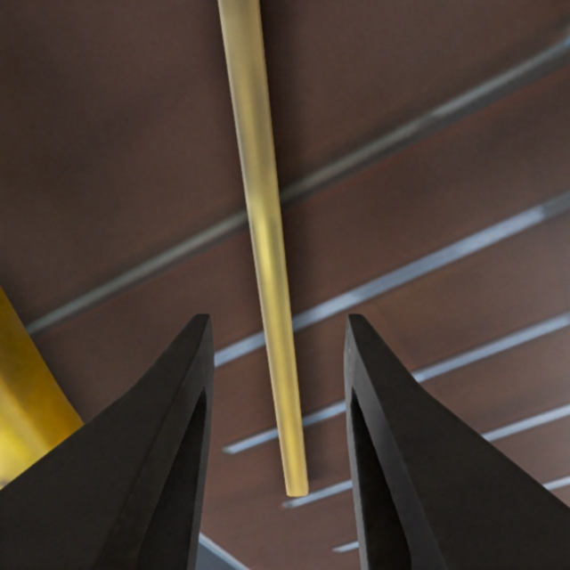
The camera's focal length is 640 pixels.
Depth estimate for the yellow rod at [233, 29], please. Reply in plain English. The depth of the yellow rod at [233, 29] is 4.3 inches.
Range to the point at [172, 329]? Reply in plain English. The point at [172, 329] appears at a camera distance of 6.3 inches.
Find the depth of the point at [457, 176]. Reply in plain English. The depth of the point at [457, 176] is 5.2 inches.
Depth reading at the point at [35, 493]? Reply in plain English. The point at [35, 493] is at a depth of 2.8 inches.
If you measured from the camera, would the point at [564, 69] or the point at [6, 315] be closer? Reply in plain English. Of the point at [564, 69] and the point at [6, 315], the one in front from the camera's view is the point at [564, 69].
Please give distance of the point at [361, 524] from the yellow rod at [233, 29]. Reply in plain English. Going straight from the point at [361, 524] to the yellow rod at [233, 29] covers 3.5 inches.
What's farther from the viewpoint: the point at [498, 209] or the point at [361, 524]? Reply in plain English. Comparing how far the point at [498, 209] and the point at [361, 524] are from the camera, the farther is the point at [498, 209].
